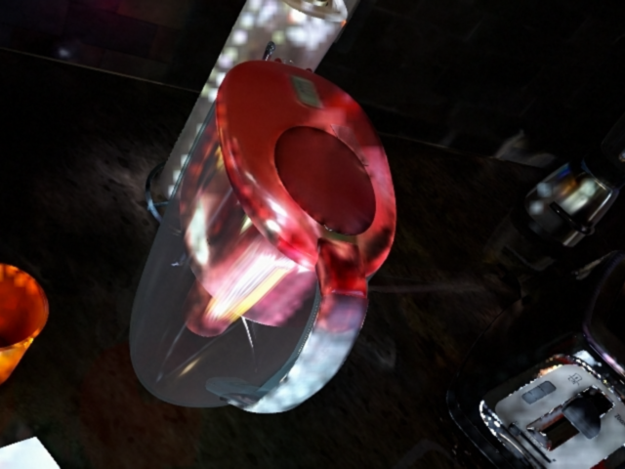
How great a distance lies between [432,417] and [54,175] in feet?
1.567

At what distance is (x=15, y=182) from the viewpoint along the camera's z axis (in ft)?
2.107

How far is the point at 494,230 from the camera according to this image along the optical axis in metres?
1.010

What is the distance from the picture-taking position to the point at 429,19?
34.38 inches

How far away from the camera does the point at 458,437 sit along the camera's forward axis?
27.75 inches

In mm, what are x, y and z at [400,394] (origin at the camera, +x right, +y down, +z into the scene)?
(97, 174, 705)

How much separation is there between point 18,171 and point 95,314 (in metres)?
0.178

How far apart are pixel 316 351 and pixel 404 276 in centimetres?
44.9

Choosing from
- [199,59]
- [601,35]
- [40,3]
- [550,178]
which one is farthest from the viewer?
[550,178]

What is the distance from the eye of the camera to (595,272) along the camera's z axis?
27.57 inches

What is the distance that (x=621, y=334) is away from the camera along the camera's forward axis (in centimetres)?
68.9

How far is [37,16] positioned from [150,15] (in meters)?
0.125

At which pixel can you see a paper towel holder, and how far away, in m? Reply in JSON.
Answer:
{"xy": [147, 191], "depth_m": 0.703}

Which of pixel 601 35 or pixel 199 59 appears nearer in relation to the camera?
pixel 199 59

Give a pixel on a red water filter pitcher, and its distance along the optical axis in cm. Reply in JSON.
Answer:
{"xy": [257, 327], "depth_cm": 45.3}

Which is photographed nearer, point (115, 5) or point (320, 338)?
point (320, 338)

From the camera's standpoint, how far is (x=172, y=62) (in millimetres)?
825

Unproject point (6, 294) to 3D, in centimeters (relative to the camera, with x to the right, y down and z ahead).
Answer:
(-23.9, 4.7, 50.5)

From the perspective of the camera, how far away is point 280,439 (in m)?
0.601
